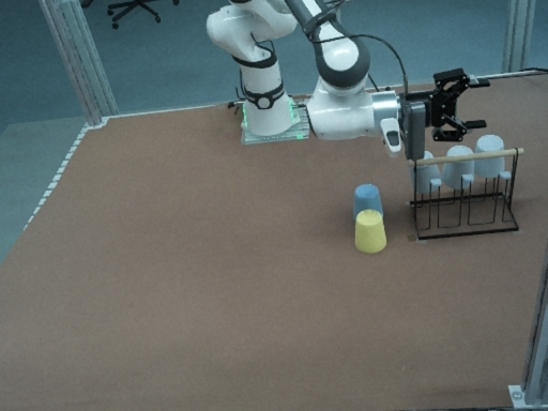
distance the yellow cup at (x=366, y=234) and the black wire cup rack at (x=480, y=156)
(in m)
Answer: about 0.3 m
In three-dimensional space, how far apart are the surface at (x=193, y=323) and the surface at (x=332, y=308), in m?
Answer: about 0.3 m
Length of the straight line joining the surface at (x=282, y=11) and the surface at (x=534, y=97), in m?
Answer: about 1.0 m
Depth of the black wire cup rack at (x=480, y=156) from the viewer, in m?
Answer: about 1.3 m
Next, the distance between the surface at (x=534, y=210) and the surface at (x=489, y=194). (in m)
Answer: about 0.1 m
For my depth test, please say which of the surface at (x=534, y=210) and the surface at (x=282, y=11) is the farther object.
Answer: the surface at (x=534, y=210)
